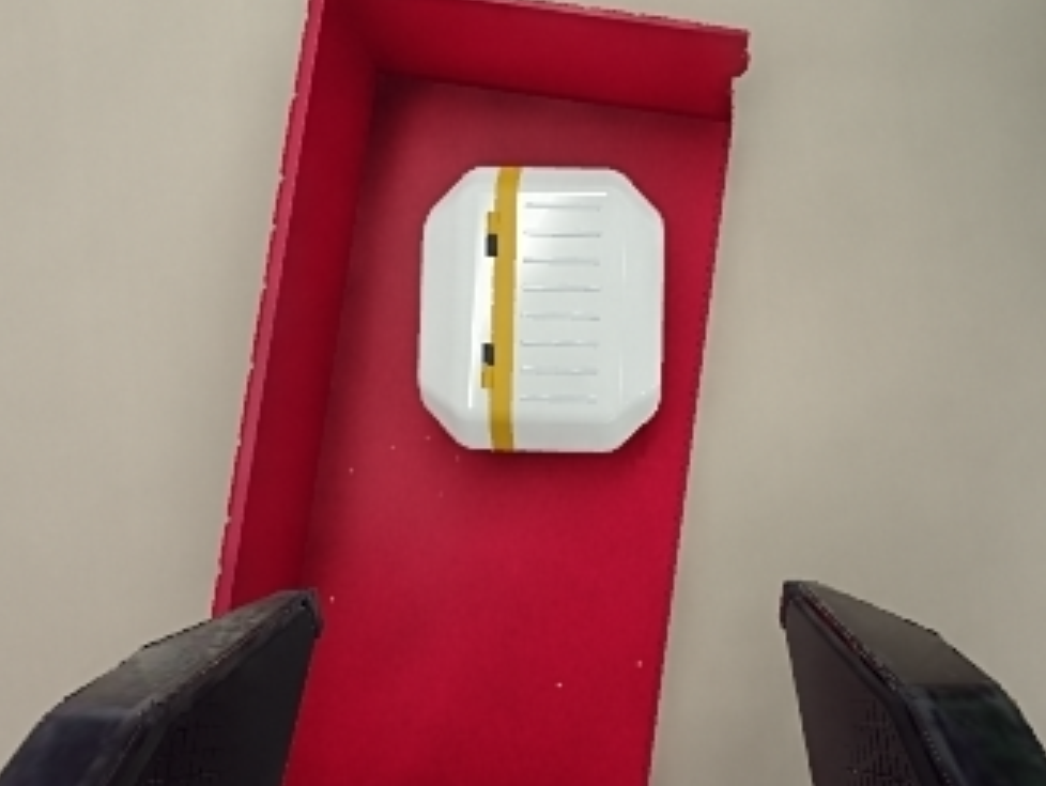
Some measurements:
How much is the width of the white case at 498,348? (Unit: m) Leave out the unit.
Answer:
0.042
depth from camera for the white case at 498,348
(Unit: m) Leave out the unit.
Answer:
0.133
